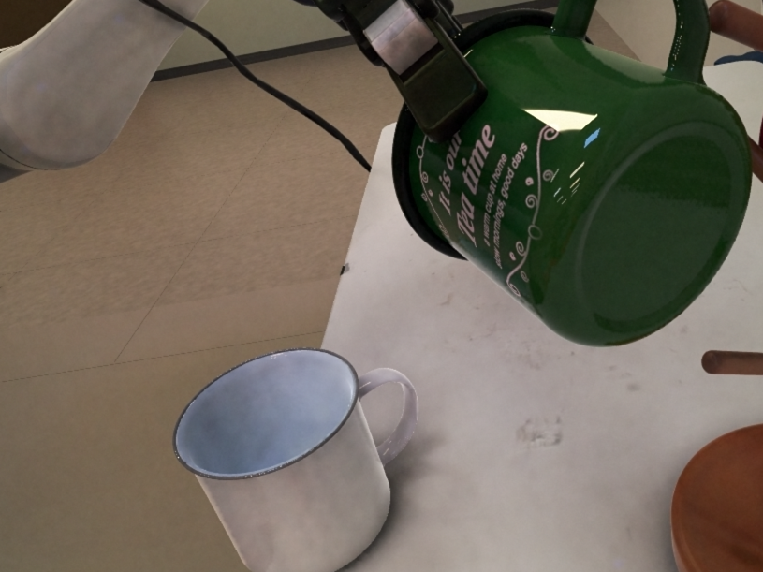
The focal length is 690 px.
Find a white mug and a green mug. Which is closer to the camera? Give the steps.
White mug: pixel (261, 460), depth ~ 46.6 cm
Green mug: pixel (637, 208), depth ~ 17.9 cm
Compare the depths: 17.9 < 46.6
Answer: green mug
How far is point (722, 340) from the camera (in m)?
0.527
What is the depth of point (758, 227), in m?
0.656
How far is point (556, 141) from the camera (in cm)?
17.1
